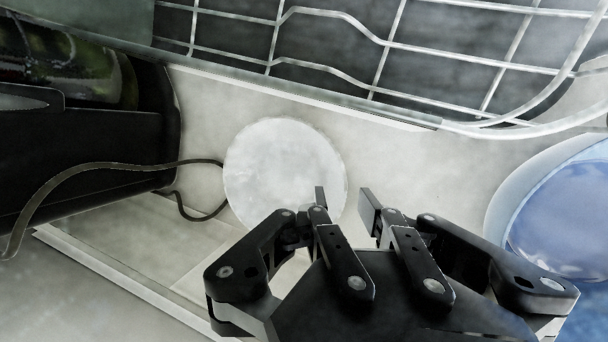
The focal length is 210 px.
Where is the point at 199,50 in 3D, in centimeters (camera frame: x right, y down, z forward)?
(-11.1, -12.7, 21.4)

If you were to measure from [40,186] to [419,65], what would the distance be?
32.8 cm

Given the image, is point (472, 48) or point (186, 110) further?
point (186, 110)

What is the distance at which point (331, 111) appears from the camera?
0.217 m

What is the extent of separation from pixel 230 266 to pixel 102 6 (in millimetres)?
222

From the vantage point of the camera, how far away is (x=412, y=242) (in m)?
0.092

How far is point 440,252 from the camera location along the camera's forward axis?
11.9 centimetres

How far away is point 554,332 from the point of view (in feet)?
0.255

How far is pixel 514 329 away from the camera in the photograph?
2.54 inches

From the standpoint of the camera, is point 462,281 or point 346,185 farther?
point 346,185

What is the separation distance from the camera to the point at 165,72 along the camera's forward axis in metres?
0.258

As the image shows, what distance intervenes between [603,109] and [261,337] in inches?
5.62

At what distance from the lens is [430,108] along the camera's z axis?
16.4 centimetres

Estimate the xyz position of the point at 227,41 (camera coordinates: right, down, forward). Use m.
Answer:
(-0.079, -0.132, 0.209)

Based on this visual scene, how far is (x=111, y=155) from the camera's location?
0.688 ft

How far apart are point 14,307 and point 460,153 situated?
40.7 cm

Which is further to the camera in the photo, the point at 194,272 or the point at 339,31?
the point at 194,272
